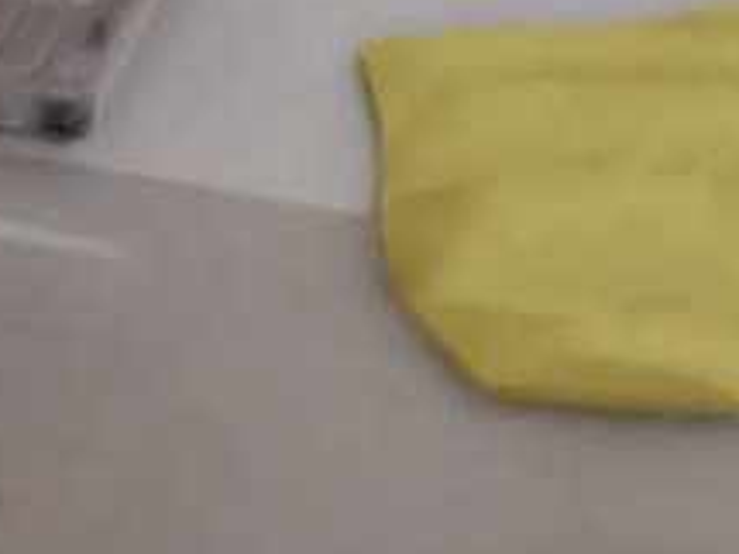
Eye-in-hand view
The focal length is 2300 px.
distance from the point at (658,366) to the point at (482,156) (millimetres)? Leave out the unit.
75
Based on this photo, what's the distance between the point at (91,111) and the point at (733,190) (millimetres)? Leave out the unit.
159
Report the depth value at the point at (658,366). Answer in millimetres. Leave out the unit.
504
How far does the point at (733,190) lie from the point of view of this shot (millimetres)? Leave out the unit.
533
